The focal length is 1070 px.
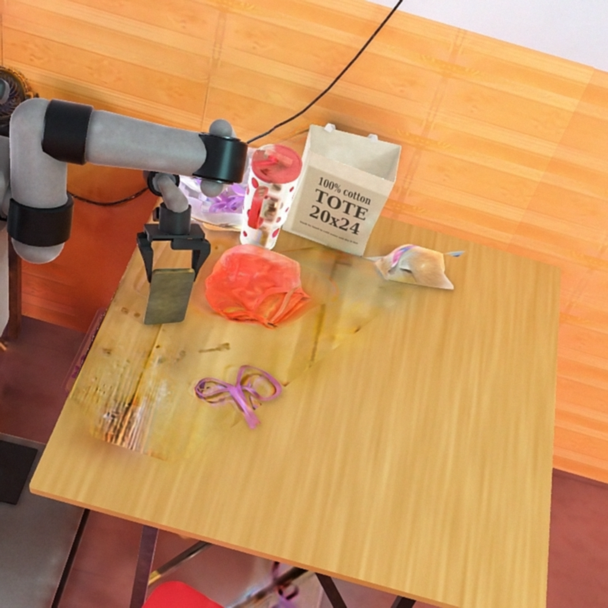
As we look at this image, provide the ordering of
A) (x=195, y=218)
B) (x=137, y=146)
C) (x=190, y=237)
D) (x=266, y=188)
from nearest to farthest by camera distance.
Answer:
(x=137, y=146)
(x=190, y=237)
(x=266, y=188)
(x=195, y=218)

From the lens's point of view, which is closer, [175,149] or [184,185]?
[175,149]

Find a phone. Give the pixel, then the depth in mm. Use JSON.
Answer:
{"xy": [174, 301], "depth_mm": 2015}

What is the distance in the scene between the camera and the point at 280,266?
217.0cm

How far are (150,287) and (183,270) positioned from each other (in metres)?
0.074

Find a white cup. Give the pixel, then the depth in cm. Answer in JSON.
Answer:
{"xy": [265, 196], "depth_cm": 211.2}

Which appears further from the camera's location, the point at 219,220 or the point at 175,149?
the point at 219,220

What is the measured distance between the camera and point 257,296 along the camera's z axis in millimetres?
2129

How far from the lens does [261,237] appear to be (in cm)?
221.0

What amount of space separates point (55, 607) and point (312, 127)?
117.3 cm

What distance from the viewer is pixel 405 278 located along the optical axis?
7.456 ft

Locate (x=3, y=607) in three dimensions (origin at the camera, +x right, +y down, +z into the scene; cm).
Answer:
(-61.8, 62.4, 219.6)

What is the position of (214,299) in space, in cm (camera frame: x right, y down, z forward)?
(-17.7, -0.9, 210.6)

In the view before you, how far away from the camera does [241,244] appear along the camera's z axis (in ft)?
7.396

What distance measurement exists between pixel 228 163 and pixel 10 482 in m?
1.136

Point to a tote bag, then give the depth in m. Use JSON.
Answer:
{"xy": [343, 218], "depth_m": 2.231}

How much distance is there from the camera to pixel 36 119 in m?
1.511

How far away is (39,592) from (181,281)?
772 mm

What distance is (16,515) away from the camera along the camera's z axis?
91.88 inches

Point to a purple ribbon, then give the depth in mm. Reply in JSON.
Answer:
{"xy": [240, 403], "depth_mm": 1982}

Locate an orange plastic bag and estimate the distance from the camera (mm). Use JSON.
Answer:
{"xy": [256, 271], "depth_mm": 2142}

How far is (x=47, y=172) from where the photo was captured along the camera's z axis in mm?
1549
